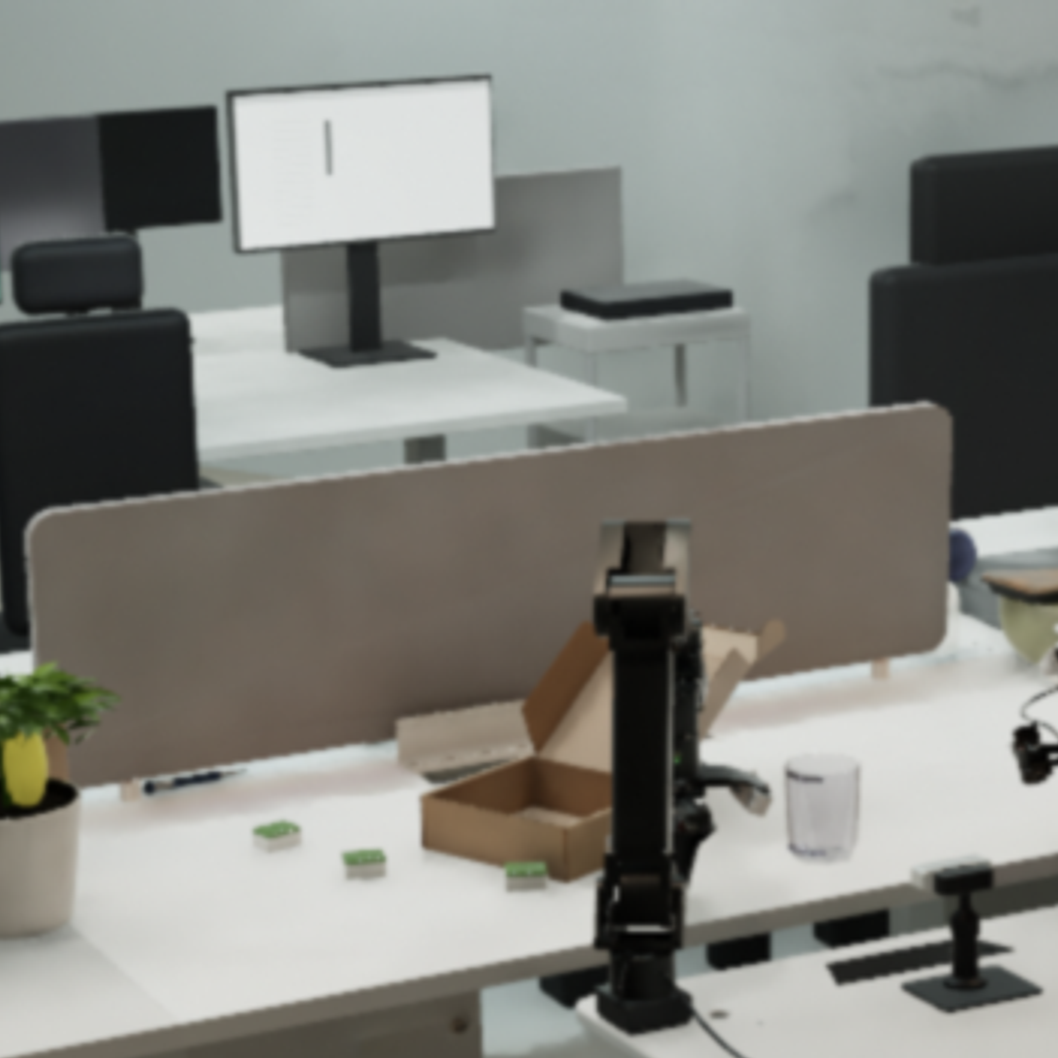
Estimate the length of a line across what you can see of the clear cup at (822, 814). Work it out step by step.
Real size ≈ 12.5 cm
Opposite edges: (822, 753), (822, 865)
Apparent size = 865 − 753 = 112 px
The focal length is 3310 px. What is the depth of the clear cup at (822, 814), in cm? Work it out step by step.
Depth = focal length × real size ÷ apparent size = 3310 × 12.5 ÷ 112 = 369.4 cm
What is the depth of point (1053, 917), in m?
3.31
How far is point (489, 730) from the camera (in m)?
3.91
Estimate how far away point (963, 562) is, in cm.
462.3
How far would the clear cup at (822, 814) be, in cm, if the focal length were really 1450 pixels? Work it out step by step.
Depth = focal length × real size ÷ apparent size = 1450 × 12.5 ÷ 112 = 161.8 cm
